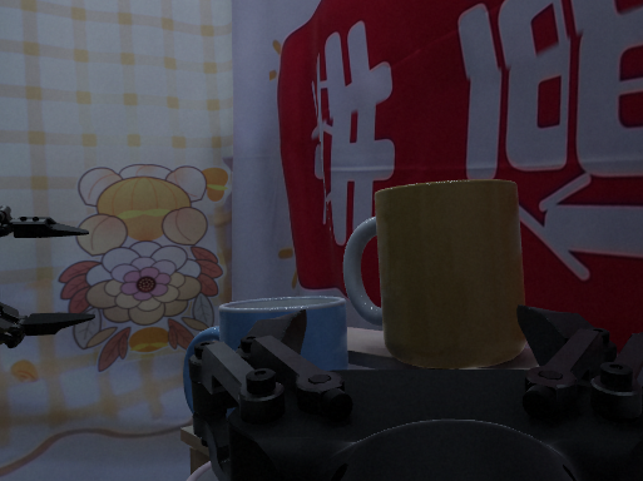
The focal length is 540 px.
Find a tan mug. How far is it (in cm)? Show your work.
Location: (434, 288)
Opposite edges: (427, 183), (439, 368)
Apparent size = √((439 − 427)² + (368 − 183)²) = 185 px
Physical size ≈ 9.8 cm
Distance = focal length × physical size ÷ apparent size = 540 × 9.8 ÷ 185 = 28.6 cm
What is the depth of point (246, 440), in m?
0.112
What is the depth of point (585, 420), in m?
0.115
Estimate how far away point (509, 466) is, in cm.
8.0
